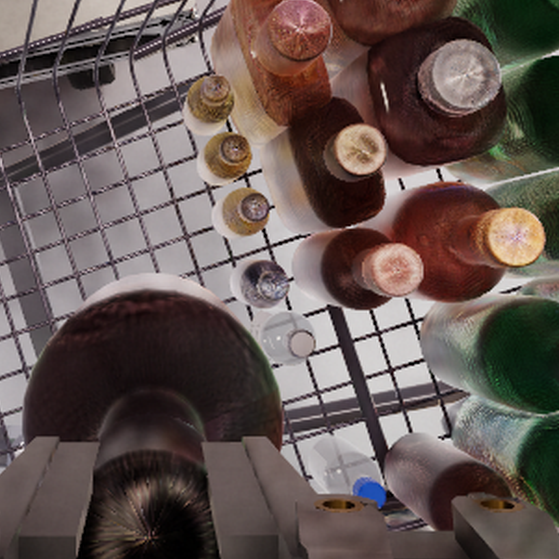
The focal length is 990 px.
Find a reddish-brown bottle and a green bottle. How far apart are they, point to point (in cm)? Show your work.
Reddish-brown bottle: pixel (364, 260), depth ≈ 51.2 cm
Green bottle: pixel (526, 353), depth ≈ 51.9 cm
Offset across the image ≈ 9.9 cm
Depth offset = 51.9 - 51.2 = 0.7 cm
Total distance = √(offset across the image² + depth offset²) = √(9.9² + 0.7²) = 9.9 cm
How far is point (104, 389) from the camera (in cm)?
23.8
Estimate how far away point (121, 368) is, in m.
0.240
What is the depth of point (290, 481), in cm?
15.1
